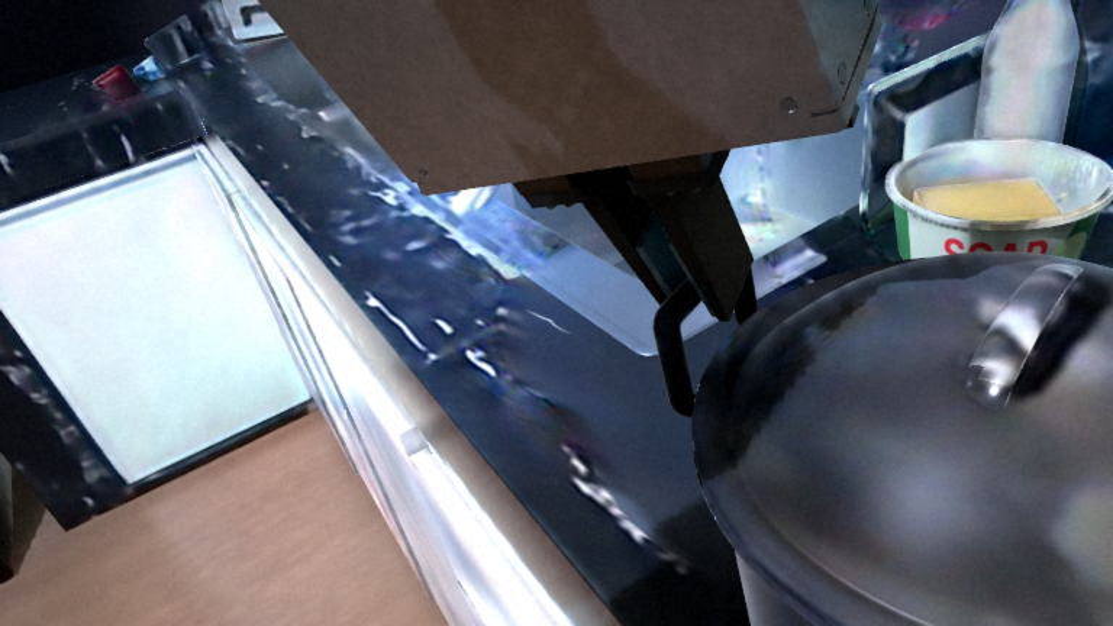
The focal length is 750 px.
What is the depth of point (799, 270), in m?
0.504
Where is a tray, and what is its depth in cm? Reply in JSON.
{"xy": [936, 103], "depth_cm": 48.8}
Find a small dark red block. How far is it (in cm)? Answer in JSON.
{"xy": [115, 87], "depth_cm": 144.9}
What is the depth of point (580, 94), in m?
0.197
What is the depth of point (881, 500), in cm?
19.1
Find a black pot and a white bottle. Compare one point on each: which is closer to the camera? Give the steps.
Black pot: at (684, 294), depth ≈ 25.7 cm
White bottle: at (1028, 58), depth ≈ 46.6 cm
Comparison: 25.7 < 46.6
Closer to the camera: black pot
